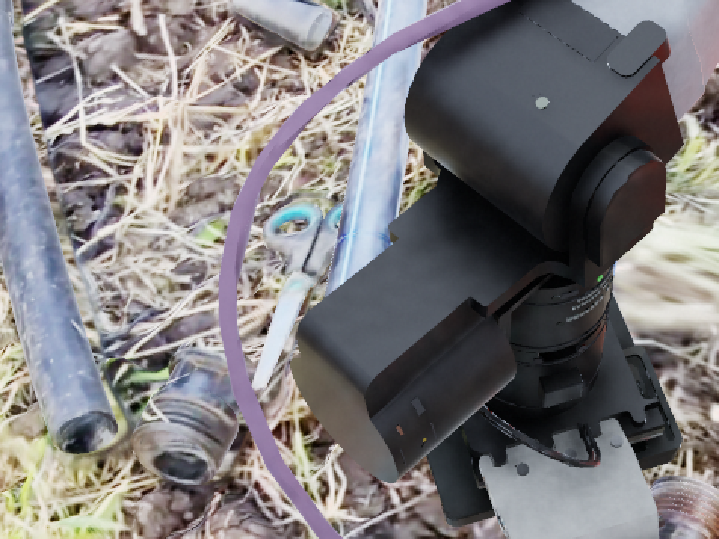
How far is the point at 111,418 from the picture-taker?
0.84m

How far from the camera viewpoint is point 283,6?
109.5 centimetres

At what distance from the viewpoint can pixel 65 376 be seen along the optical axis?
2.778ft

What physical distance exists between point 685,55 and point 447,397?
0.14m

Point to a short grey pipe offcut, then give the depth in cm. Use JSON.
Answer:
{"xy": [293, 20], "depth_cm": 109.1}

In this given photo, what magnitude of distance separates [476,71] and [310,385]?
0.426 feet

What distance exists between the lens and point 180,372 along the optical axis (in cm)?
86.9

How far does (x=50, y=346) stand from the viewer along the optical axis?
2.830 feet

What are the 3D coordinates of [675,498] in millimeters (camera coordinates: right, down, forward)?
(156, 113, 790)

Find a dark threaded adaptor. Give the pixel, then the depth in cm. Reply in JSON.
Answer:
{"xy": [204, 431], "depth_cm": 84.0}

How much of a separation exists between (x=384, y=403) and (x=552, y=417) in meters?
0.13

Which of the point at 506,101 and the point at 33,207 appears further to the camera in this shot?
the point at 33,207

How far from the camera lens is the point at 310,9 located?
42.95 inches

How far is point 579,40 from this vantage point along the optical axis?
1.689ft

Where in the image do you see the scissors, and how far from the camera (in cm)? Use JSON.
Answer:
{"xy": [301, 252], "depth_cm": 95.4}

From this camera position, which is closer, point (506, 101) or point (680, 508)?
point (506, 101)

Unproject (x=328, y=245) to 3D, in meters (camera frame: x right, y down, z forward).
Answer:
(-0.018, -0.014, 0.953)

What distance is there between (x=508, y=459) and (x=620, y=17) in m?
0.21

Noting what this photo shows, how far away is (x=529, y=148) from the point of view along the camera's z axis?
20.02 inches

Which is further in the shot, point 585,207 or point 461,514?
point 461,514
